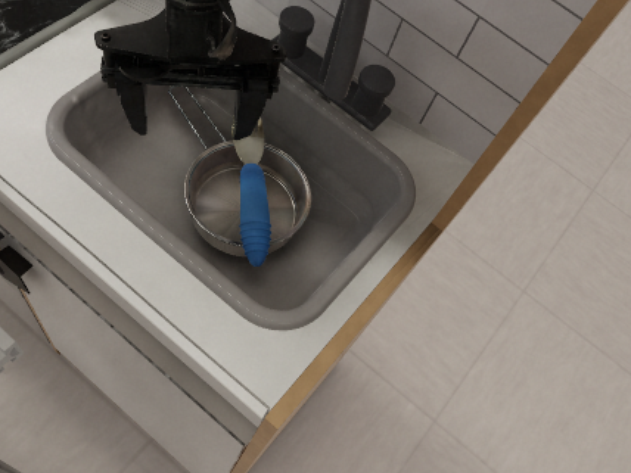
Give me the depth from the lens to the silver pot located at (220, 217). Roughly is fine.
Estimated at 19 inches.

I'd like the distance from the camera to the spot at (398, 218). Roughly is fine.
That's 18 inches.

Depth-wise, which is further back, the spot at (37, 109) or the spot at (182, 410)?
The spot at (182, 410) is farther.

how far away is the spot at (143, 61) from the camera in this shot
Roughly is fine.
13 inches from the camera.

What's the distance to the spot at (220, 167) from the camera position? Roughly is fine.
Estimated at 20 inches.

